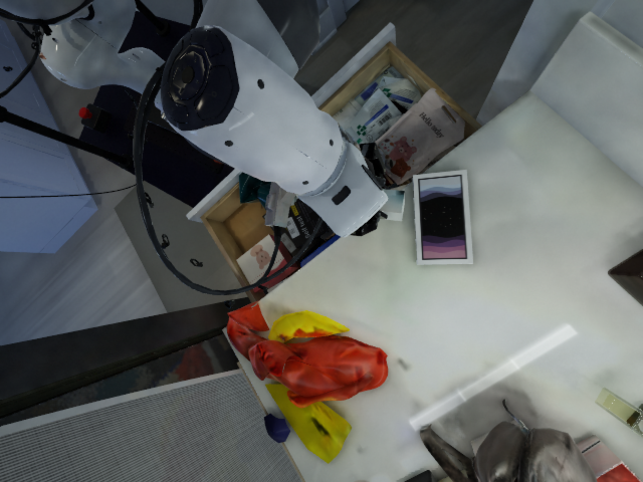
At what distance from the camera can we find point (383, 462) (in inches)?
21.03

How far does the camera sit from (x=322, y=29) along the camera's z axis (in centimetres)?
161.2

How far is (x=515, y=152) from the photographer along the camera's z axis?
0.516 m

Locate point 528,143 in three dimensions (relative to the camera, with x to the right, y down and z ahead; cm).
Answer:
(38.8, -18.3, 51.1)

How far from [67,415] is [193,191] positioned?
2.465ft

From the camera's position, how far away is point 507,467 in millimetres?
372

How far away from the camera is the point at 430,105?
2.224 ft

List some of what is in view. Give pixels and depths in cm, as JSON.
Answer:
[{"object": "white packet", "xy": [409, 96], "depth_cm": 74.4}, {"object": "grey bag", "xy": [527, 456], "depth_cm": 36.9}, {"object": "white box", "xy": [434, 222], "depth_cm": 51.9}, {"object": "white drawer", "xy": [379, 46], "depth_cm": 72.1}]

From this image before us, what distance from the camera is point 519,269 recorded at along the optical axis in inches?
19.57

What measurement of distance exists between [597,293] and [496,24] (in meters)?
1.603

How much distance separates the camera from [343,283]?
1.932ft

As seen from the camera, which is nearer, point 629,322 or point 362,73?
point 629,322

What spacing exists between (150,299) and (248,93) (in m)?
2.140

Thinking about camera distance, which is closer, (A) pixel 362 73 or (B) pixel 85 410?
(B) pixel 85 410

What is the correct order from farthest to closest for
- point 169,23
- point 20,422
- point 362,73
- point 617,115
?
point 169,23 → point 362,73 → point 617,115 → point 20,422

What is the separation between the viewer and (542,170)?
501mm

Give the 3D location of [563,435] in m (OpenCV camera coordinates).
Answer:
(0.342, 0.275, 0.386)

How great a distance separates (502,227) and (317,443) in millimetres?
562
